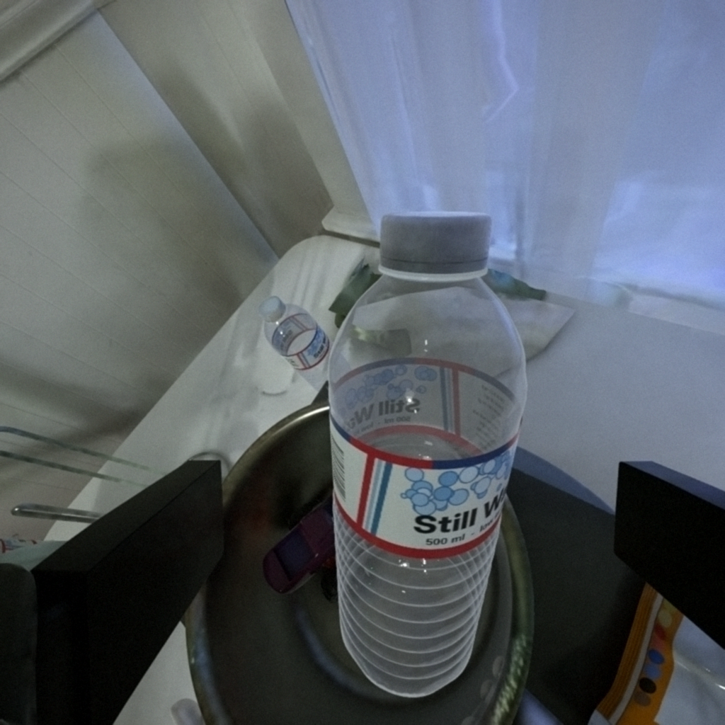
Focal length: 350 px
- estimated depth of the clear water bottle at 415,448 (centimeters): 9.1
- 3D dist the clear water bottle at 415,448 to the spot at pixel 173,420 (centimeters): 65.2
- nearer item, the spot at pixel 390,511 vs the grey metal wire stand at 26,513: spot at pixel 390,511
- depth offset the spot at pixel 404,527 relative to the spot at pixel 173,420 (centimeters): -52.9
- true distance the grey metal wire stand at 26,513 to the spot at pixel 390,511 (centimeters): 38.8
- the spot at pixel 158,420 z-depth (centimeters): 64.5
